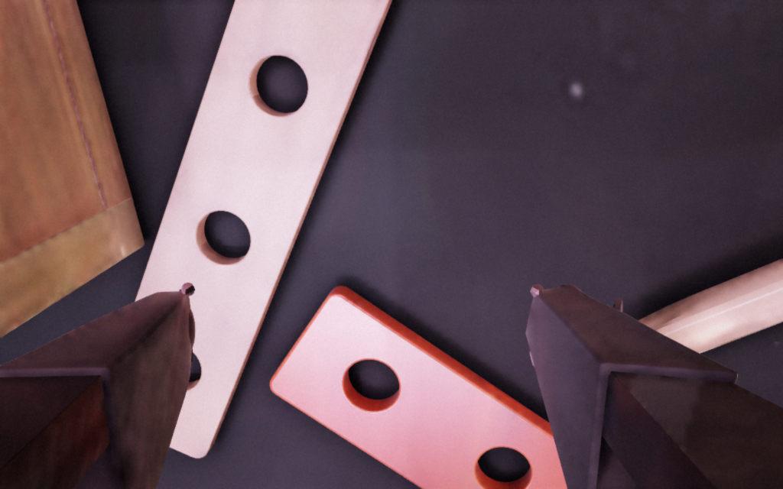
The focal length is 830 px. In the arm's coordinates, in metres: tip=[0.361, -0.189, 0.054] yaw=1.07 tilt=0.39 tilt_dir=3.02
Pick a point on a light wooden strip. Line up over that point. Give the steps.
Light wooden strip: at (230, 164)
Spot straight below the gripper: (417, 192)
Offset right in the image ≈ -0.039 m
Offset up in the image ≈ 0.007 m
Image right, in the arm's axes = (cos(yaw), sin(yaw)) = (cos(1.07), sin(1.07)) = (0.480, 0.877)
Image up, in the arm's axes = (-sin(yaw), cos(yaw)) = (-0.877, 0.480)
Move = offset right × image right + offset up × image up = -0.039 × (0.480, 0.877) + 0.007 × (-0.877, 0.480) = (-0.025, -0.031) m
Target = tip + move = (0.361, -0.189) + (-0.025, -0.031) = (0.336, -0.220) m
Distance to move = √((-0.025)² + (-0.031)²) = 0.040 m
Lined up to begin with (within 0.02 m)? 0.040 ≥ 0.02, so no
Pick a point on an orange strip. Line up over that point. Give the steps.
Orange strip: at (430, 424)
Spot straight below the gripper: (417, 192)
Offset right in the image ≈ 0.005 m
Offset up in the image ≈ -0.052 m
Image right, in the arm's axes = (cos(yaw), sin(yaw)) = (cos(1.07), sin(1.07)) = (0.480, 0.877)
Image up, in the arm's axes = (-sin(yaw), cos(yaw)) = (-0.877, 0.480)
Move = offset right × image right + offset up × image up = 0.005 × (0.480, 0.877) + (-0.052) × (-0.877, 0.480) = (0.048, -0.021) m
Target = tip + move = (0.361, -0.189) + (0.048, -0.021) = (0.409, -0.210) m
Distance to move = √(0.048² + (-0.021)²) = 0.052 m
Lined up to begin with (within 0.02 m)? 0.052 ≥ 0.02, so no
